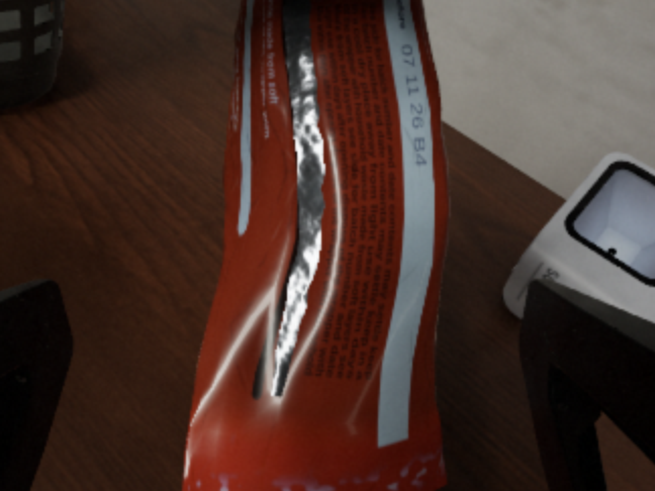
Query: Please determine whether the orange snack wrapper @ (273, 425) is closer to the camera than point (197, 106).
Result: yes
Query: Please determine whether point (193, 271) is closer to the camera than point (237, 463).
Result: no
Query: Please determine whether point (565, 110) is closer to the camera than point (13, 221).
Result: no
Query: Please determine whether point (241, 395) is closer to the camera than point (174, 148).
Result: yes
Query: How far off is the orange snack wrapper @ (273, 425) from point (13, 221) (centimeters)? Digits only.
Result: 34.3
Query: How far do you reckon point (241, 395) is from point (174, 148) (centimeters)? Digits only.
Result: 39.9
